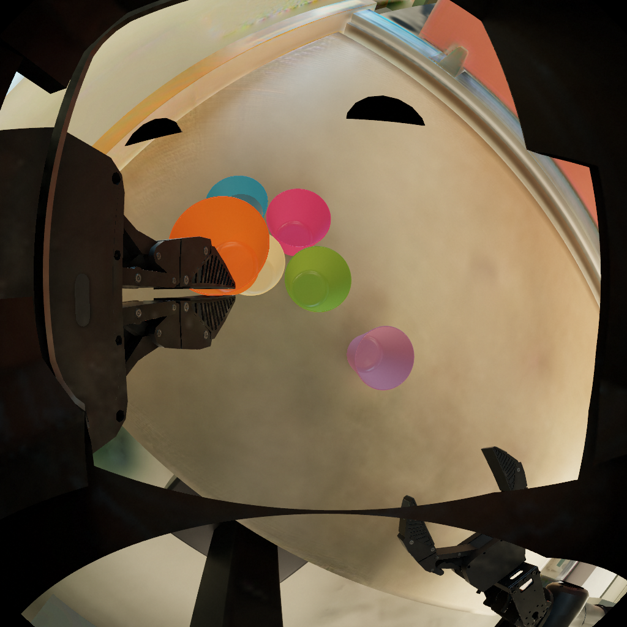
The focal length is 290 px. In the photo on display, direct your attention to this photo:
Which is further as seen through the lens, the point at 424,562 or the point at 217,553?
the point at 217,553

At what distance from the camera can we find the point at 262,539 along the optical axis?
65.9 cm

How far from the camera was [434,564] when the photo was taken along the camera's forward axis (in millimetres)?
206

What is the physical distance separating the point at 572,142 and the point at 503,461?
36.6cm

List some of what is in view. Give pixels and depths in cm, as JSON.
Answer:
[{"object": "purple cup", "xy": [371, 363], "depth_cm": 41.7}, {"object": "bright pink cup", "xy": [289, 221], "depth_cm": 41.1}, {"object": "green cup", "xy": [308, 286], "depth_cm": 41.0}]

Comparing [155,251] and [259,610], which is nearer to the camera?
[155,251]

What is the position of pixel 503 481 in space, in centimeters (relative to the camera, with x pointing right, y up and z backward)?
(22.4, -19.8, -24.8)

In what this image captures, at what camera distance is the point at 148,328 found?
11.1 cm

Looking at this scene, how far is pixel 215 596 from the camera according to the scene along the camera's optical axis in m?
0.399

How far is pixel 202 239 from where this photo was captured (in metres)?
0.150

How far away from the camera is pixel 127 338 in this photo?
0.340 feet

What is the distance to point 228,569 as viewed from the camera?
0.475 metres

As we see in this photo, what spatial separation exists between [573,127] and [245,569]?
32.01 inches

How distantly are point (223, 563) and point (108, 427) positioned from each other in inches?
30.46

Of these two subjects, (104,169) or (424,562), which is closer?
(104,169)

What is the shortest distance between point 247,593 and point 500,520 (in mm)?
748

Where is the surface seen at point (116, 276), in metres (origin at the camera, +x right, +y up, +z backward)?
(-0.056, 0.010, -0.068)

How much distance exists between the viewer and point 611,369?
0.010 meters
